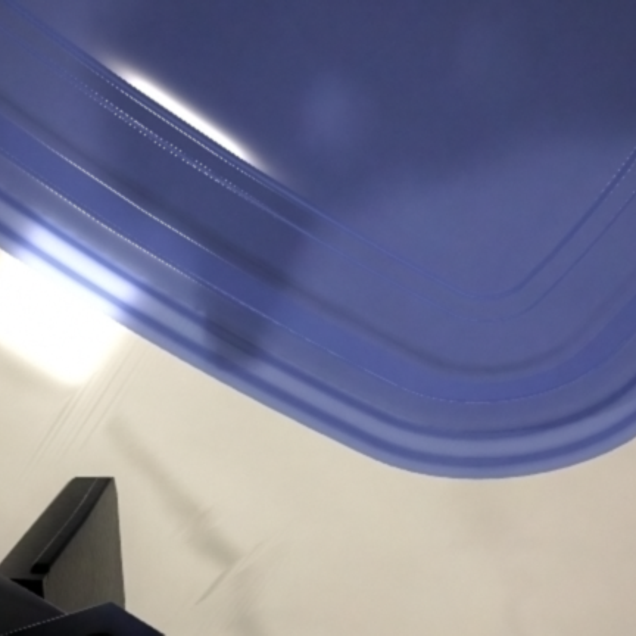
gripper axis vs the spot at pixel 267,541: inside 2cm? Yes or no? no
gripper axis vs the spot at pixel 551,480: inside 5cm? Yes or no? yes
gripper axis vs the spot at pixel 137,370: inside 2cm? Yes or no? no
